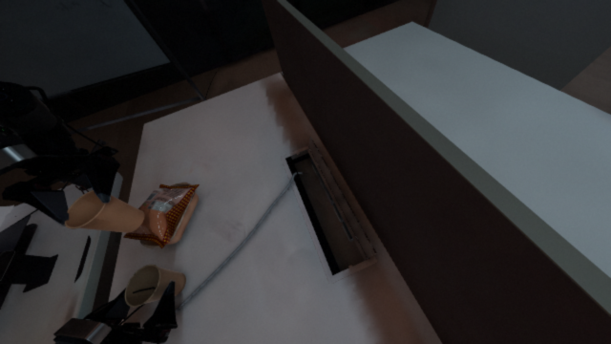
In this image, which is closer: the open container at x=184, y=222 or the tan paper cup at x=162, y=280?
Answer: tan paper cup
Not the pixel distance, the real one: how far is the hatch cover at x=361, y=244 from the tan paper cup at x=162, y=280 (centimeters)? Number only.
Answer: 44.8
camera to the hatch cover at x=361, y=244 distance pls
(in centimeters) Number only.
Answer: 42.4
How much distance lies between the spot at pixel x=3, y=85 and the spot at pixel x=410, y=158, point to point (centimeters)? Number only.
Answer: 59.9
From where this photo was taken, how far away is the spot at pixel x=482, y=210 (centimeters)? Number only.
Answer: 13.4
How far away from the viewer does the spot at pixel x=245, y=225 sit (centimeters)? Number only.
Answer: 51.2
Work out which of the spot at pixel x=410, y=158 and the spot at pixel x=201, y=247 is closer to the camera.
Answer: spot at pixel x=410, y=158
